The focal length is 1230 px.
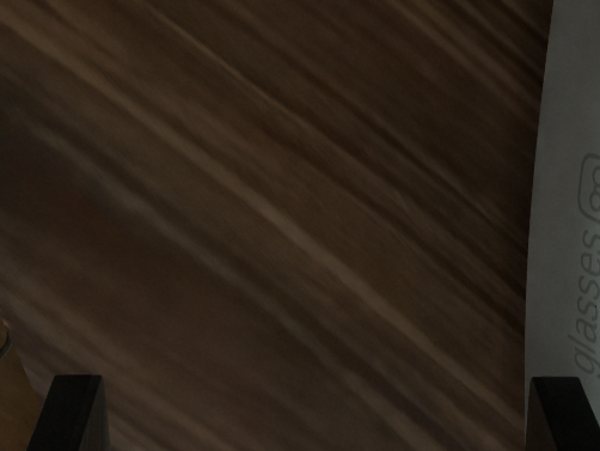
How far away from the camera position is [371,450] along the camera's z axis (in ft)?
0.969

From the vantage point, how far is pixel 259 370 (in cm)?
29.0

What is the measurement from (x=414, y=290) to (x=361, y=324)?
1.5cm

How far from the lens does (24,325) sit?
28.9 centimetres

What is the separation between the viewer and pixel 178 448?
298 mm

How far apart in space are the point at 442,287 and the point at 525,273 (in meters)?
0.019

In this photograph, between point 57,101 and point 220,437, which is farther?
point 220,437

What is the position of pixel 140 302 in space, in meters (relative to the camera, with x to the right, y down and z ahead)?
(-0.037, 0.018, 0.285)

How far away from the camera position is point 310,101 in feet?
0.878

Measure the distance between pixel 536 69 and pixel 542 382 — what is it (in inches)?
4.28

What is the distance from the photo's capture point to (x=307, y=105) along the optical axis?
0.268 meters

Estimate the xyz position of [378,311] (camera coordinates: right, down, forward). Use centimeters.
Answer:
(1.8, 2.0, 28.3)

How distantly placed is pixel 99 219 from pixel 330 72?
0.062 metres

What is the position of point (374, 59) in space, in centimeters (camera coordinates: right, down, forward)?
(1.6, -3.5, 26.4)

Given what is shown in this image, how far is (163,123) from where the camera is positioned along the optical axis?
271mm

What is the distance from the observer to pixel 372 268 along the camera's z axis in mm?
280

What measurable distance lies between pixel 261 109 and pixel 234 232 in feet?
0.096

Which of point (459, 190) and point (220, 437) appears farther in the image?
point (220, 437)

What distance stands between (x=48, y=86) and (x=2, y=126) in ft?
0.046

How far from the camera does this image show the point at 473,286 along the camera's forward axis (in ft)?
0.919
